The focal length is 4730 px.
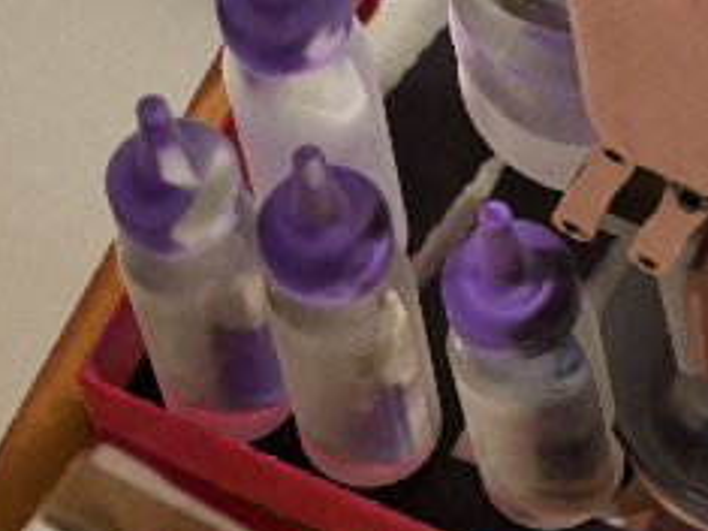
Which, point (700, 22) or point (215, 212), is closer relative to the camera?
point (700, 22)

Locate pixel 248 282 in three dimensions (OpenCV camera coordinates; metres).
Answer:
(-0.026, 0.004, 1.178)

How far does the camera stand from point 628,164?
3.170 ft

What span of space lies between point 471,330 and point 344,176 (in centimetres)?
5.0

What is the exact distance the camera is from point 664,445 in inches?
47.96

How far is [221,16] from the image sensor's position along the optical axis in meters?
1.154

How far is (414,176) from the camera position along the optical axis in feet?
4.212

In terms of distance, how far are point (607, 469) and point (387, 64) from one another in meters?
0.147

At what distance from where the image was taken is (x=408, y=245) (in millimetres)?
1275

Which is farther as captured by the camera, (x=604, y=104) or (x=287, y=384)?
(x=287, y=384)

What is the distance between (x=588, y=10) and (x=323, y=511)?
13.83 inches

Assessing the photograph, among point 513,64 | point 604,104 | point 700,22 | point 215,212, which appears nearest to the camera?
point 700,22

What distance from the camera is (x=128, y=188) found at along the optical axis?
45.25 inches

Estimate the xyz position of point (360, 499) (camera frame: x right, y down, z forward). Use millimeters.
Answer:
(2, 60, 1212)

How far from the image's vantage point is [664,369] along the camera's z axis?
3.998 ft

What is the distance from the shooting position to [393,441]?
122.0 cm

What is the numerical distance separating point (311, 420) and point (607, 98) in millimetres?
297
